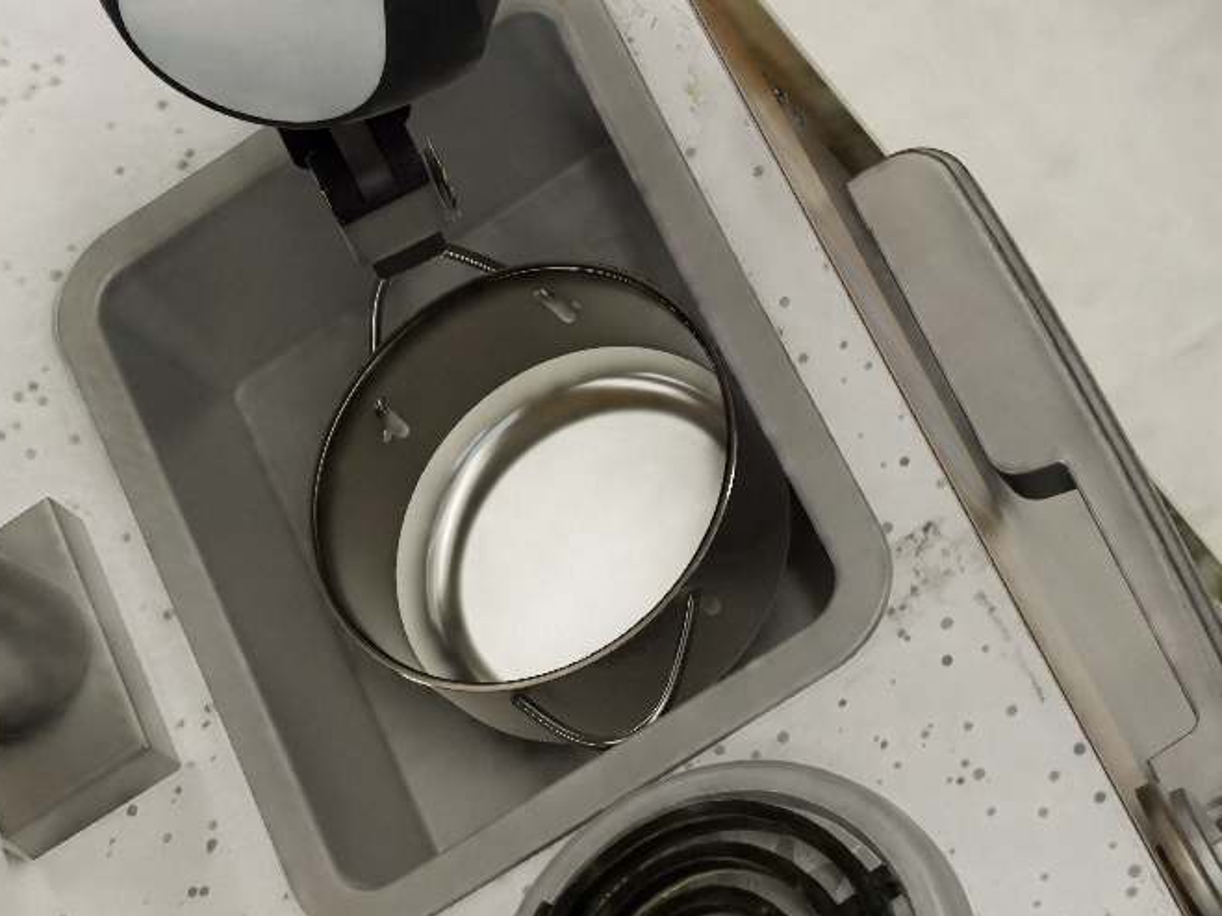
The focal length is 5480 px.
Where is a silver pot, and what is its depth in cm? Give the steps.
Location: (573, 497)
Edge pixels: (328, 421), (782, 574)
Apparent size = sqrt((782 - 328)**2 + (574 - 421)**2) = 479 px
True size ~ 13.6 cm
Depth = focal length * true size / apparent size = 5480 * 13.6 / 479 = 155.6 cm
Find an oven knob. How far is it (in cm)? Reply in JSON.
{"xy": [1211, 852], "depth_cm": 138.9}
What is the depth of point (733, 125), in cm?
150.8
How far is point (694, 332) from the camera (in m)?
1.492
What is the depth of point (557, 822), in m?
1.444
